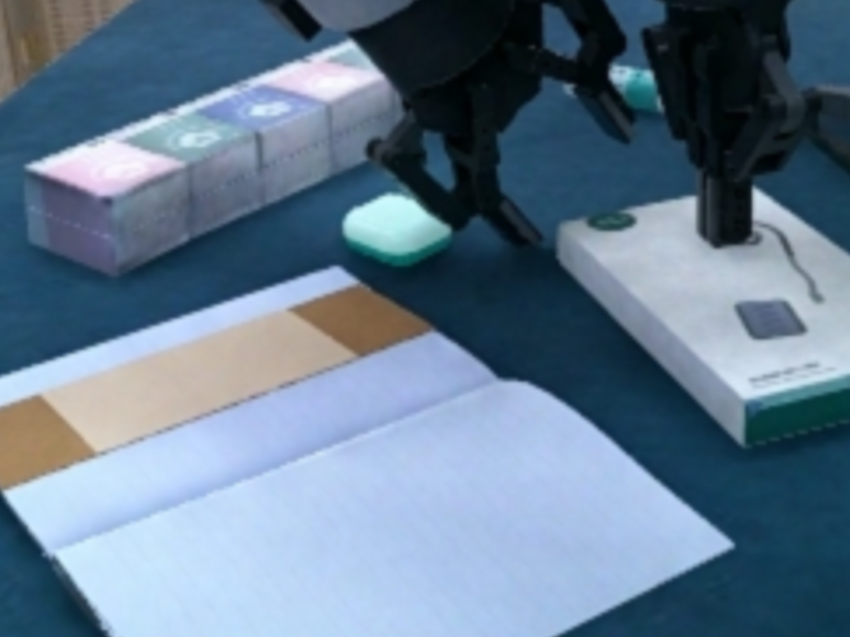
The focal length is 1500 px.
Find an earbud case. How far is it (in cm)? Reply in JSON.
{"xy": [390, 239], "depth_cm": 76.2}
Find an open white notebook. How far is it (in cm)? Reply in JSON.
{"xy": [232, 551], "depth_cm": 53.7}
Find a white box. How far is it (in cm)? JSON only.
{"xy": [767, 299], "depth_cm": 66.7}
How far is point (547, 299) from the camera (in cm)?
72.8
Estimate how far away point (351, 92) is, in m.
0.884
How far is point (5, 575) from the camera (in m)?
0.557
